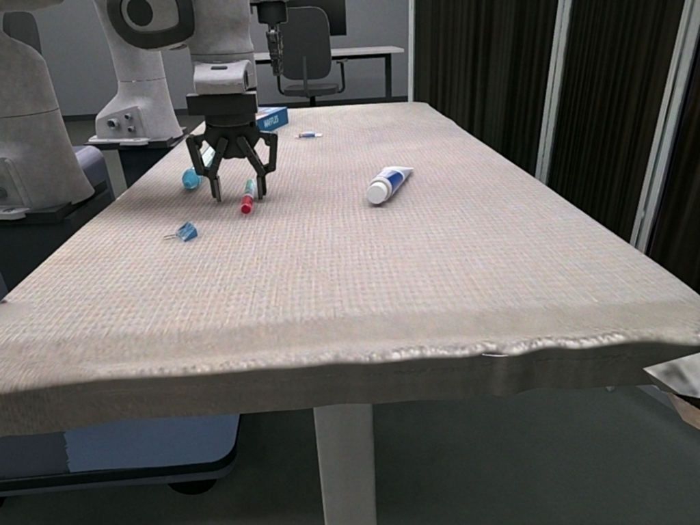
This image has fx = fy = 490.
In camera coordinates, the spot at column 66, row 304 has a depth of 50.9 cm.
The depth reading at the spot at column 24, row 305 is 51.1 cm.
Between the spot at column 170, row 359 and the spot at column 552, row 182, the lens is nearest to the spot at column 170, row 359.
